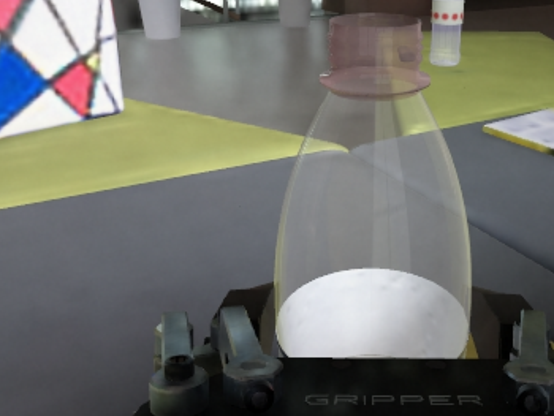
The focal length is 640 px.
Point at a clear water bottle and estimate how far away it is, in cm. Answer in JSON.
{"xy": [341, 298], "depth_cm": 18.0}
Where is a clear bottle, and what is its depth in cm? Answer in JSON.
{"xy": [440, 54], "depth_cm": 134.7}
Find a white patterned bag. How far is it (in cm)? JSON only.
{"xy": [59, 29], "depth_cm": 88.9}
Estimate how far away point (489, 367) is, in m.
0.135
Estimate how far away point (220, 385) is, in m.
0.125
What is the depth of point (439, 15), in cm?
132.0
